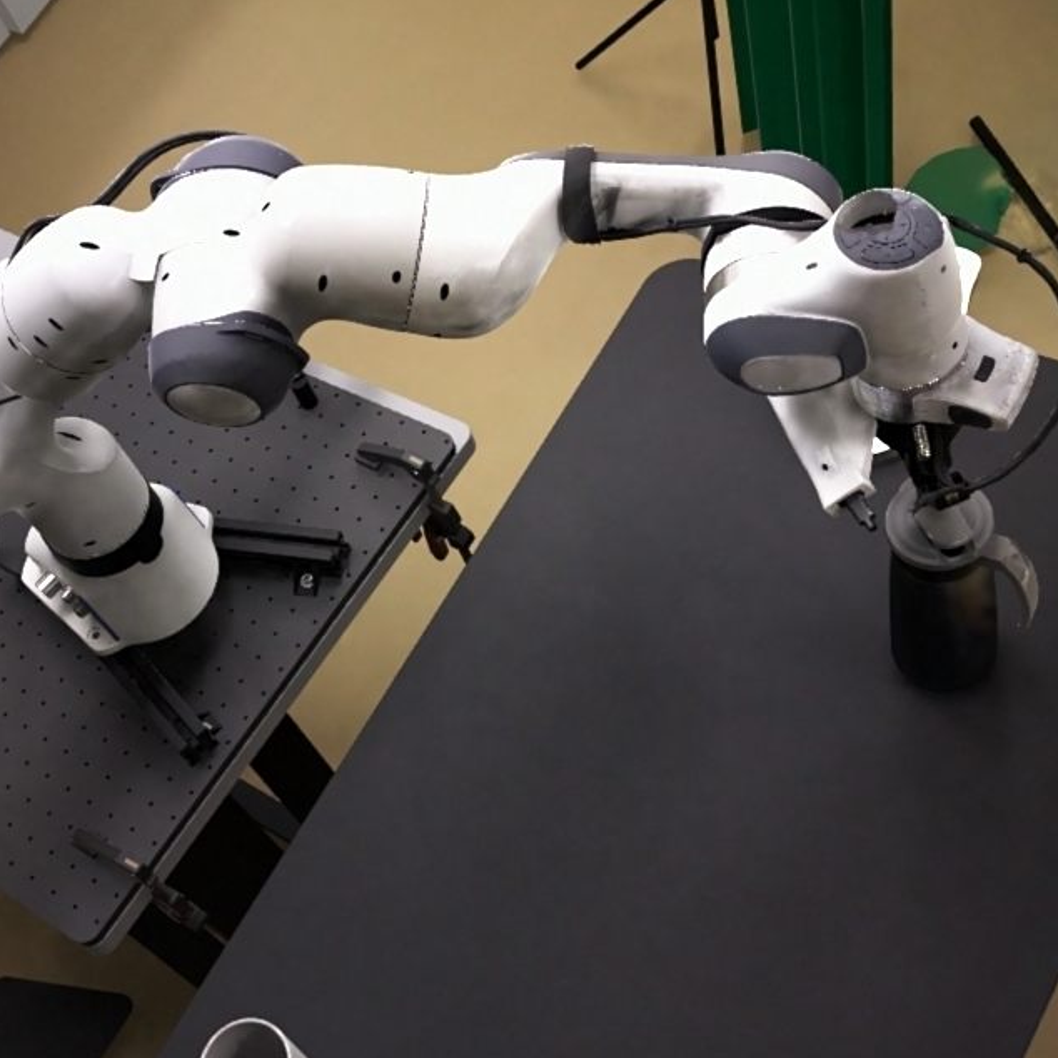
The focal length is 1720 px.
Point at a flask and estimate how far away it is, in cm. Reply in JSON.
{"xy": [948, 648], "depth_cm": 152.0}
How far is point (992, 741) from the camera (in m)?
1.563
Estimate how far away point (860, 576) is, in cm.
168.0
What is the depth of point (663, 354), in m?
1.875
